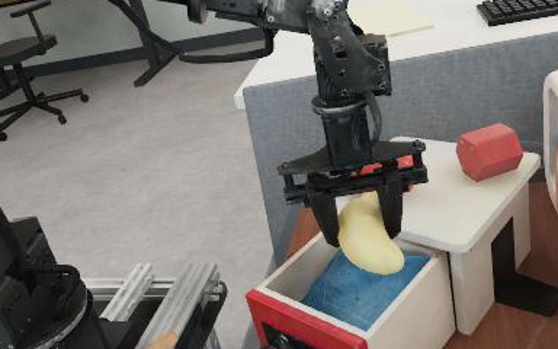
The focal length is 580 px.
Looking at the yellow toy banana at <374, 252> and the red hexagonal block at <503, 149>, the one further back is the red hexagonal block.
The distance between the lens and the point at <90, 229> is 7.3 feet.
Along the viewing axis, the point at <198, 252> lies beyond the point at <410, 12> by 2.3 feet.
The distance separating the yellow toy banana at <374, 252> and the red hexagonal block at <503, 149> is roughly 0.6 feet.
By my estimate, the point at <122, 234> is 7.0 feet from the camera.
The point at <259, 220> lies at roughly 6.6 feet from the camera.
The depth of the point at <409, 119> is 2.4 feet.
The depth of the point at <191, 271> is 2.1 feet.
